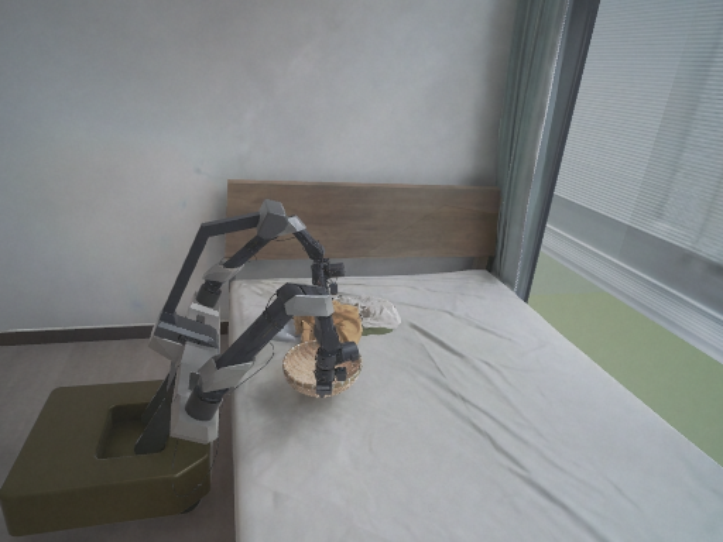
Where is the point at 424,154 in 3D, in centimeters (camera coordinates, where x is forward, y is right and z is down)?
(265.0, 34.4, -63.8)

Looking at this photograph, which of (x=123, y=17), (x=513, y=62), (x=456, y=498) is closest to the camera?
(x=456, y=498)

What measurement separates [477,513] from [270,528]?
54.4 centimetres

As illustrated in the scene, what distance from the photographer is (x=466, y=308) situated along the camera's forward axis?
2394mm

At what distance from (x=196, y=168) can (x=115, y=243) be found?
562 millimetres

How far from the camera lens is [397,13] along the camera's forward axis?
233.0cm

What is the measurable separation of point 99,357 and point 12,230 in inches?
28.60

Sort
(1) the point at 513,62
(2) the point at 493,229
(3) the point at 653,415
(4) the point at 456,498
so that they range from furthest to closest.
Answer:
1. (2) the point at 493,229
2. (1) the point at 513,62
3. (3) the point at 653,415
4. (4) the point at 456,498

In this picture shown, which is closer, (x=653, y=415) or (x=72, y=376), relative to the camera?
(x=653, y=415)

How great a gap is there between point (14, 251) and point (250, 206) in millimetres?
1136

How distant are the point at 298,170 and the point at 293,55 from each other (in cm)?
54.2

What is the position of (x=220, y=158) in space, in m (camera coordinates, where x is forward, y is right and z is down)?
(2.390, -0.694, -0.554)

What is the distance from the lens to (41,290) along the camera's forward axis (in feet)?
7.945

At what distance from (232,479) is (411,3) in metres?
2.253

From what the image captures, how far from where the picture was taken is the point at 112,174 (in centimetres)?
229.3

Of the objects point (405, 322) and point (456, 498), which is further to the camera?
point (405, 322)

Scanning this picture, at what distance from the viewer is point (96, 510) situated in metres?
1.458

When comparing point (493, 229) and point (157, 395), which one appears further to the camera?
point (493, 229)

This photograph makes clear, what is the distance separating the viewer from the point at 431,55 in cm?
244.9

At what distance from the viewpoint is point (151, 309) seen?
2608mm

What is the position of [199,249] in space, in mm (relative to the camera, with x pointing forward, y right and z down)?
(1485, -496, -67)

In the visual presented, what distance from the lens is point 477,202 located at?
8.965ft

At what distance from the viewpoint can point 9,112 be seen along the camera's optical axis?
2.092 m
